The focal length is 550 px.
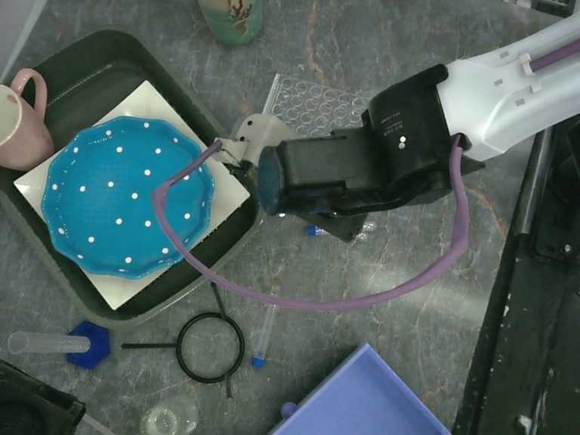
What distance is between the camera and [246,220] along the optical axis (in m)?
0.698

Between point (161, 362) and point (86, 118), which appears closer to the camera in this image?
point (161, 362)

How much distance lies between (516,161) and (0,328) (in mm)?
680

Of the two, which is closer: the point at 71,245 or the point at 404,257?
the point at 71,245

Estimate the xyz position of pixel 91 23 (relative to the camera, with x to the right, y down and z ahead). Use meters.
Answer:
(-0.279, -0.274, 0.778)

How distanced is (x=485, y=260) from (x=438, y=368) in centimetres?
14.3

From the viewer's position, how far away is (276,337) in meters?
0.664

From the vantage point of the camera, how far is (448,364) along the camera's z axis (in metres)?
0.649

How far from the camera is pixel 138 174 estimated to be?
66.7cm

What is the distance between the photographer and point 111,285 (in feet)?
2.142

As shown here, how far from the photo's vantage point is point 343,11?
767 mm

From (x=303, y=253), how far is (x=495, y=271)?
0.771 ft

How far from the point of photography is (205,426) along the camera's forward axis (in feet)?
2.109

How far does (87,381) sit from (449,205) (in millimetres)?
493

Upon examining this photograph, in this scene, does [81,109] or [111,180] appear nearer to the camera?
[111,180]

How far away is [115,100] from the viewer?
74.5 centimetres

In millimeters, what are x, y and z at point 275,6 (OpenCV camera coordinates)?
(-21, -296, 773)
